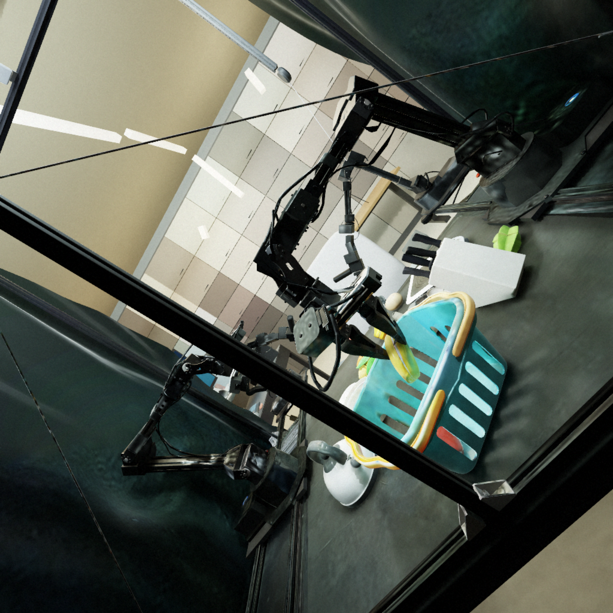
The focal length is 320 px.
Work out whether the toy kettle near x=356, y=488 or the surface at x=113, y=366 is the more distant one.
Answer:
surface at x=113, y=366
Looking at this photo, what's the depth of the surface at x=600, y=249 (centimeters)? Digits only.
Answer:
44.9
delta depth the surface at x=75, y=512 vs the surface at x=607, y=190 (centimeters)? Digits only.
Answer:
18.9
what is distance of the surface at x=546, y=348 to the camera
Use centimeters. Digits only.
Answer:
43.3
What's the front-to-back distance from the surface at x=345, y=466 to the surface at x=143, y=398, relative to the camera (centimeters)? Digits only.
Answer:
42.6
